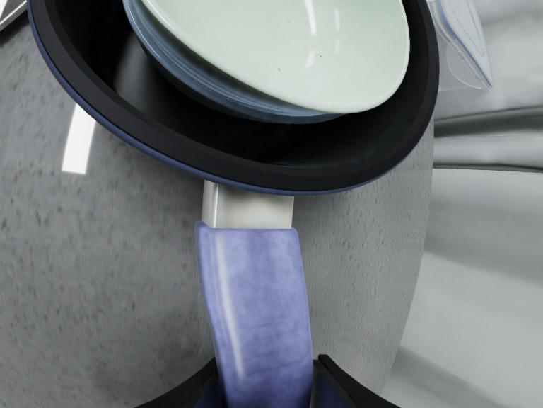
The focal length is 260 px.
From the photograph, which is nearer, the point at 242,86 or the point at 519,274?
the point at 242,86

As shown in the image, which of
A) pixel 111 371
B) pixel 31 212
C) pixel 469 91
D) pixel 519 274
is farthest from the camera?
pixel 469 91

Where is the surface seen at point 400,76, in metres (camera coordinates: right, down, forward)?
(0.056, -0.055, 0.094)

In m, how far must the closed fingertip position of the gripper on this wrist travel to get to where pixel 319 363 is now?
0.024

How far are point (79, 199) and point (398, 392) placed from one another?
15.82 inches

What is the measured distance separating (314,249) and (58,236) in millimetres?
158

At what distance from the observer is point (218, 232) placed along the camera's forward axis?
0.071 m

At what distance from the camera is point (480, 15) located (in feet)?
0.640

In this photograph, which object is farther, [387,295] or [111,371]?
[387,295]

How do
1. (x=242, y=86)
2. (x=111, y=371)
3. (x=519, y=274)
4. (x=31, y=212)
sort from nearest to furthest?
(x=242, y=86) < (x=31, y=212) < (x=111, y=371) < (x=519, y=274)

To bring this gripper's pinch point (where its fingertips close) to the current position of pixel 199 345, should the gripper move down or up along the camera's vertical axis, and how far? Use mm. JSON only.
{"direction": "down", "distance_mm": 22}

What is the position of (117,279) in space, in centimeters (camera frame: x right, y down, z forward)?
(-8.2, 4.0, 11.7)

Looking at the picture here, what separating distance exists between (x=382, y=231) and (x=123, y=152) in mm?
200

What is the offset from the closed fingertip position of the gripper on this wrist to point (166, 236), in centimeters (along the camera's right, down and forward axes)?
(-5.4, -4.8, 4.7)

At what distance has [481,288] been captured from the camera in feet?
0.682

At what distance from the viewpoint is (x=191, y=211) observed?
0.135m

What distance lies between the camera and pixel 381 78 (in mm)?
101

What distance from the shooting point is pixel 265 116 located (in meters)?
0.086

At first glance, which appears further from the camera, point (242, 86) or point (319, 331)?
point (319, 331)

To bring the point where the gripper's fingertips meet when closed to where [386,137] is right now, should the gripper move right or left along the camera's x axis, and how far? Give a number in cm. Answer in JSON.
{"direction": "right", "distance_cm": 4.7}

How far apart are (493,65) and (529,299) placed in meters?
0.260

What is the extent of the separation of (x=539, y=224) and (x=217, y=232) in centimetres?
27.6

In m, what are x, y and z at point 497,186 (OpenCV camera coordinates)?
(0.226, -0.017, 0.190)

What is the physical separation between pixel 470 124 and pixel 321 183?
32.2 centimetres

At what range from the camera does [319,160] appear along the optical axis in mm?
99

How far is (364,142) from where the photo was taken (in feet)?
0.327

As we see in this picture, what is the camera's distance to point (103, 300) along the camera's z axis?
11.4 cm
